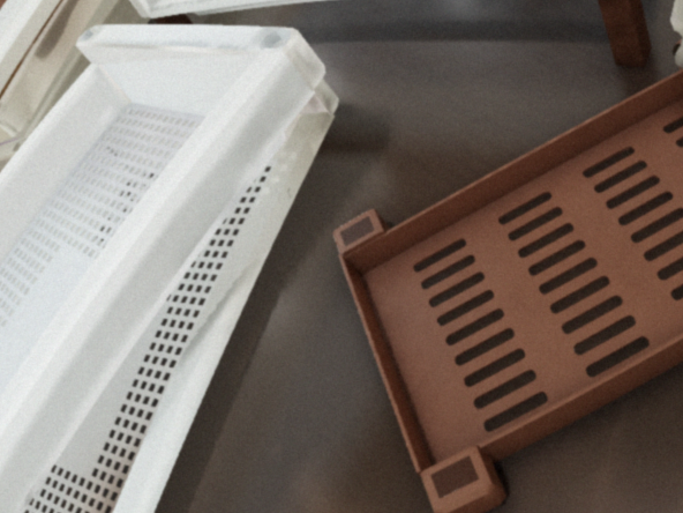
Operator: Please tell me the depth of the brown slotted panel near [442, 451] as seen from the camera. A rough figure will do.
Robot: Approx. 0.38 metres
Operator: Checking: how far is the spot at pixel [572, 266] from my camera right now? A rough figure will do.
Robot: Approx. 0.40 metres
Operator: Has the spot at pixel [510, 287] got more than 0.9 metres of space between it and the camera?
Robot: No
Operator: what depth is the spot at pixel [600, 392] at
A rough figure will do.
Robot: Approx. 0.34 metres
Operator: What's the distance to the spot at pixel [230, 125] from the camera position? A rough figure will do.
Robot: Approx. 0.41 metres
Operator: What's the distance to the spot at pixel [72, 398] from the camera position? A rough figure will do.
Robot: Approx. 0.37 metres
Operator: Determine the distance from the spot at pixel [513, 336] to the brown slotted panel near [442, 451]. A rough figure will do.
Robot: Approx. 0.08 metres
